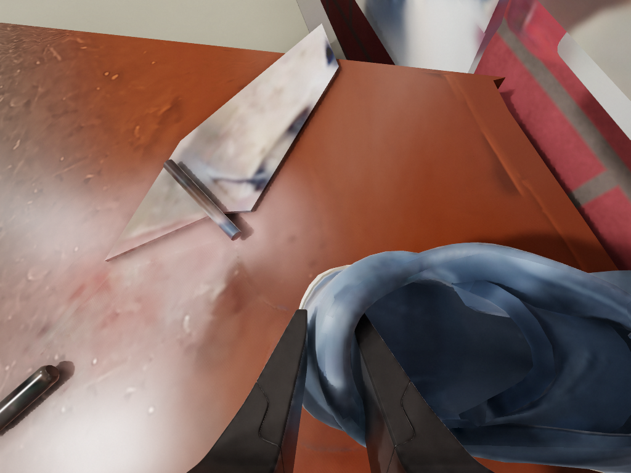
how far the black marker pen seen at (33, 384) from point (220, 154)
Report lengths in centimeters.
20.7 cm
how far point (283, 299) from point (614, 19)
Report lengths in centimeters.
21.3 cm
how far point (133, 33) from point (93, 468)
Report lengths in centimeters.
42.0 cm
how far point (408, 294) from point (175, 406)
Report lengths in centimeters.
17.4 cm
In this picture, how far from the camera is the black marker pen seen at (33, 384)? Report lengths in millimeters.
219 mm
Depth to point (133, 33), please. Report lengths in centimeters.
37.6 cm
